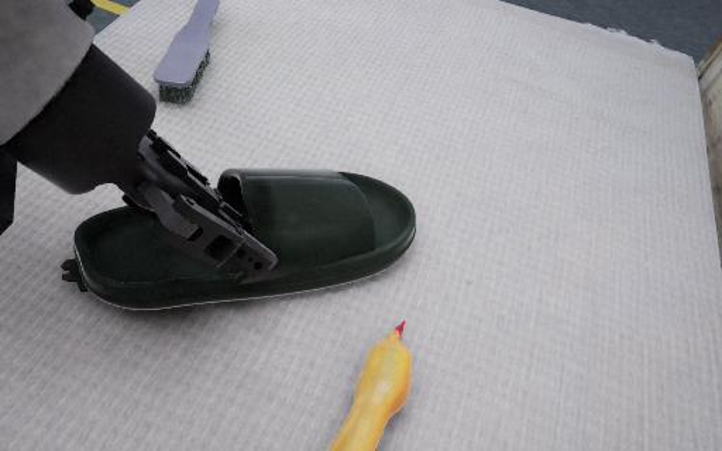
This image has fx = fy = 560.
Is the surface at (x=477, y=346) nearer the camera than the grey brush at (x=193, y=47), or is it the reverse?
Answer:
The surface at (x=477, y=346)
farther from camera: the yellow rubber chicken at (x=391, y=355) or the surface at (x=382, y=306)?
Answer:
The surface at (x=382, y=306)
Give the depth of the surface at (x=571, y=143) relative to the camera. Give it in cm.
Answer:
63.4 cm
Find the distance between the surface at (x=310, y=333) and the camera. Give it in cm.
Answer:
43.0 cm
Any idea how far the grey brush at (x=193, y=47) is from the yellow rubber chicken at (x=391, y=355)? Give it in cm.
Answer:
41.2 cm
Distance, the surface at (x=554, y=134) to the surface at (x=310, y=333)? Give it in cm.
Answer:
38.3 cm
